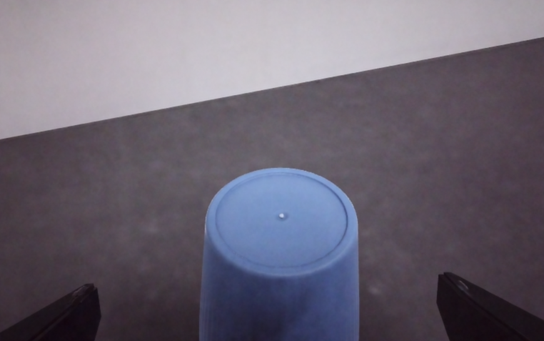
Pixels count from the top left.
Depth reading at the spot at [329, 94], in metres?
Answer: Close to 0.52 m.
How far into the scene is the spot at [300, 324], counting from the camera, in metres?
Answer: About 0.17 m.
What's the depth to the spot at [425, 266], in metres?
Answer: I'd say 0.34 m.
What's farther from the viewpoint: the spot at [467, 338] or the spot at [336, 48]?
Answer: It would be the spot at [336, 48].
